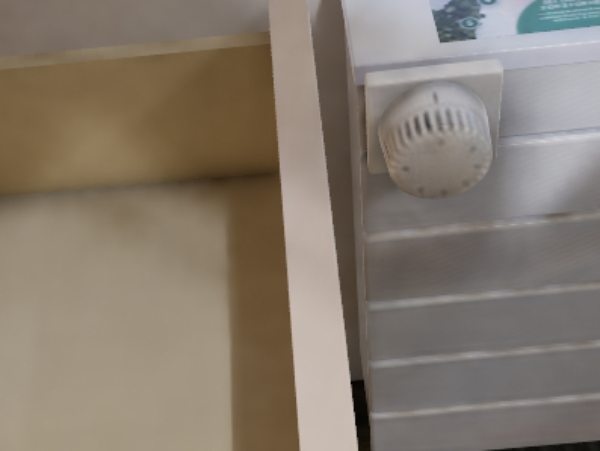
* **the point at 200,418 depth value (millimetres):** 516
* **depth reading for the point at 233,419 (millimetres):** 514
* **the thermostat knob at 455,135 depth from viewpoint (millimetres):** 576
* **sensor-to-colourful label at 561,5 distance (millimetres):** 616
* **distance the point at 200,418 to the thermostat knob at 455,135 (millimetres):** 208
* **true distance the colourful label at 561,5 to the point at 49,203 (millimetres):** 326
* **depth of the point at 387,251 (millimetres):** 713
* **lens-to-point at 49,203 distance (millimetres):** 625
